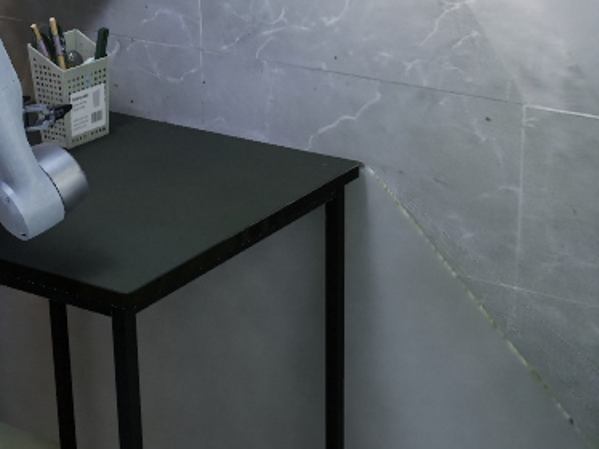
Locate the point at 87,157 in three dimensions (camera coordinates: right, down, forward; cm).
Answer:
(-34.4, -10.8, 240.3)

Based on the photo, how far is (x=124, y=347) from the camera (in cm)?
196.8

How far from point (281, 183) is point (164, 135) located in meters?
0.310

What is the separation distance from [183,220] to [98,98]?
1.372 feet

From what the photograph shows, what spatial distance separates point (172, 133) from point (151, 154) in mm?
109

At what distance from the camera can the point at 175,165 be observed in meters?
2.364

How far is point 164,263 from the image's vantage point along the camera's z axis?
78.80 inches

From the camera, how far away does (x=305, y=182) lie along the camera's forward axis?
90.20 inches

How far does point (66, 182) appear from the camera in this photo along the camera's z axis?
189.3 centimetres

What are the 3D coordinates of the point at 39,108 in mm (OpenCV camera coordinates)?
(-408, -182, 2325)

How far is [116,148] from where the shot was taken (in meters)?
2.446

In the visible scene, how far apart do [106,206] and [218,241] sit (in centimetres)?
22.3

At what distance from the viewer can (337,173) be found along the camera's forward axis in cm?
232.3

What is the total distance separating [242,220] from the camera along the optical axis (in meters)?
2.145

